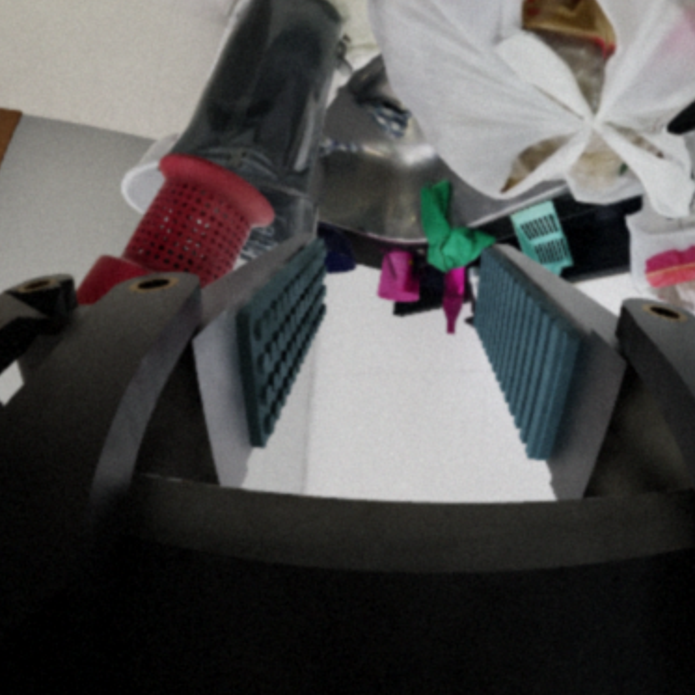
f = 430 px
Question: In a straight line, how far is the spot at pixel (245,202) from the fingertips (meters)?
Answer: Distance is 0.130 meters.

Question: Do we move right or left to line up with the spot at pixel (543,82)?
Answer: Right!

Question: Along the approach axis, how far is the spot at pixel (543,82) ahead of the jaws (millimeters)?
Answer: Something like 72 millimeters.

